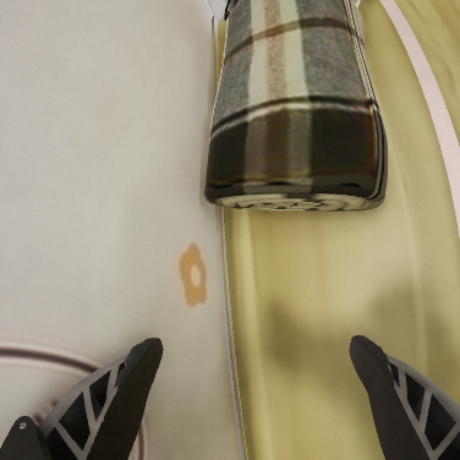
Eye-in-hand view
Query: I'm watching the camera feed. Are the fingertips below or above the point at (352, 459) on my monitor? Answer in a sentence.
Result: In the picture, the fingertips are above the point at (352, 459).
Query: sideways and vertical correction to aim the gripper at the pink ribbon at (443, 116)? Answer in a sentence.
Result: Go 14.9 cm to the right and 10.3 cm up.
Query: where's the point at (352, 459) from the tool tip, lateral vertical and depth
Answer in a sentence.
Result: That's 7.6 cm to the right, 15.4 cm down and 1.8 cm forward.
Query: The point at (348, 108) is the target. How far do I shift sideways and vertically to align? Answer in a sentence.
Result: Slide 5.6 cm to the right and 9.9 cm up.
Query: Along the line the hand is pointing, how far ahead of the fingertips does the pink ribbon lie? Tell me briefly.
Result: Around 13.5 cm to go.
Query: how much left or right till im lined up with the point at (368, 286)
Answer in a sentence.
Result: It comes to 8.1 cm to the right.
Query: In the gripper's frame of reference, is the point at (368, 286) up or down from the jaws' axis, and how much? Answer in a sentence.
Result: The TCP, moving up or down in the end effector's frame to center on the point at (368, 286), needs to go 2.7 cm down.
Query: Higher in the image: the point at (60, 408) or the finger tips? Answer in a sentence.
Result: In the image, the finger tips appear higher than the point at (60, 408).
